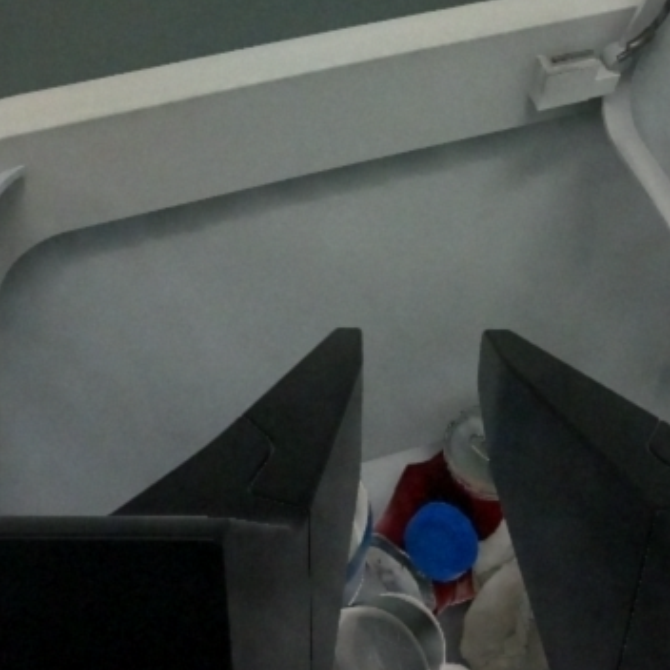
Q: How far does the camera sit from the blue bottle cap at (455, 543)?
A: 399 mm
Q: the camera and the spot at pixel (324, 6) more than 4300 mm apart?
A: no
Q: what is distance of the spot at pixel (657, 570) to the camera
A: 57 mm
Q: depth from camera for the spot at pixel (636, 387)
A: 302 mm
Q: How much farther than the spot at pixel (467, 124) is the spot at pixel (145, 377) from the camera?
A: 86 mm
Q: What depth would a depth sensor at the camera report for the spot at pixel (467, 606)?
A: 426 mm
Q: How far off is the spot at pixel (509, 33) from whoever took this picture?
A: 172 mm
